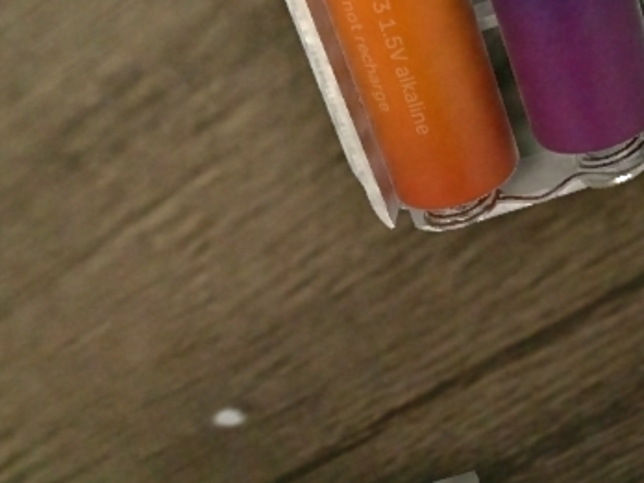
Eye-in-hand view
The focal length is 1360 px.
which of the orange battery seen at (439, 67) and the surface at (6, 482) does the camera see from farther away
The surface at (6, 482).
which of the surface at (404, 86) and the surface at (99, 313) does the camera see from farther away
The surface at (99, 313).
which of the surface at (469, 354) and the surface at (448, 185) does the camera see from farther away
The surface at (469, 354).
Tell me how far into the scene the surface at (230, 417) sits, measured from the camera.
Roughly 13.4cm.
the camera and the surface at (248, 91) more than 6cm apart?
Yes.
